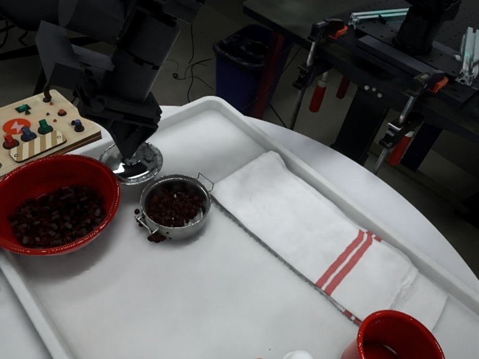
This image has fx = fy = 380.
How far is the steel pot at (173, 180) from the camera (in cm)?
54.8
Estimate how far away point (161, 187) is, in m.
0.572
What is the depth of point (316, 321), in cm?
48.1
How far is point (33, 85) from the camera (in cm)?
190.9
